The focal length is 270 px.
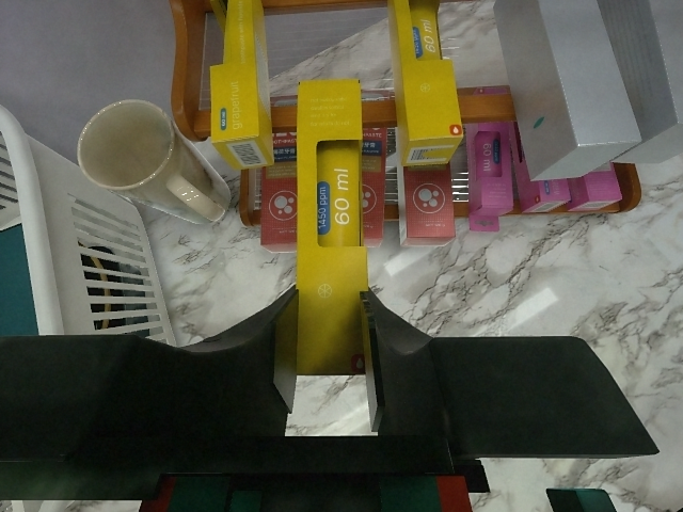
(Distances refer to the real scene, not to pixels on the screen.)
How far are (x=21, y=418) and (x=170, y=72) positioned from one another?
1.442 feet

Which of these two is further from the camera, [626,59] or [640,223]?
[640,223]

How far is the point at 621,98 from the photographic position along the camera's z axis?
16.5 centimetres

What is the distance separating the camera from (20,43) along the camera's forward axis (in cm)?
25.1

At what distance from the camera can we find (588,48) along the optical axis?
0.173m

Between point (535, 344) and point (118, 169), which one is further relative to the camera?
point (118, 169)

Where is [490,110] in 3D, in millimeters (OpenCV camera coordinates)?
(121, -119, 217)

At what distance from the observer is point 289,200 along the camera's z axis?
0.312 metres

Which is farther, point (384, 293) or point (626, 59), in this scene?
point (384, 293)

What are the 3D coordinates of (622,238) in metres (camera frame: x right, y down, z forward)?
(0.373, -0.023, 0.354)

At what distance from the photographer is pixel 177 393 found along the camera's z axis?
42 millimetres

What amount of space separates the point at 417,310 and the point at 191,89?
0.334m

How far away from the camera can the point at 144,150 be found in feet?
1.021

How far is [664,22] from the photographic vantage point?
0.175 metres

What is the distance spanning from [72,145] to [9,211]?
0.146 metres

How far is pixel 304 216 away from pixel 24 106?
39.2cm

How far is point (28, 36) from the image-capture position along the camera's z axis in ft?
0.821
